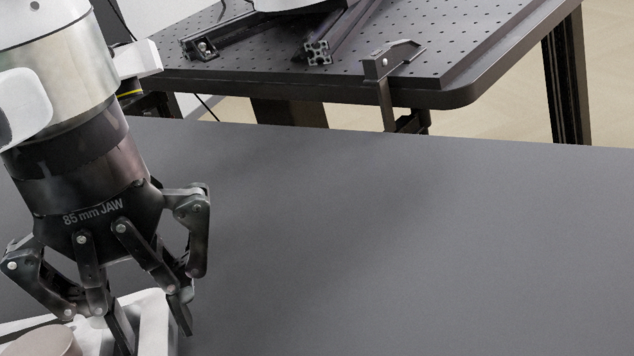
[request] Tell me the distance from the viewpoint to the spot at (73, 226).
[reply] 17.4 inches
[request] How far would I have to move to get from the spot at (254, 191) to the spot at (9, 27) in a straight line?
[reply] 14.4 inches
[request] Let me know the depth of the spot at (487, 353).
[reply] 16.8 inches
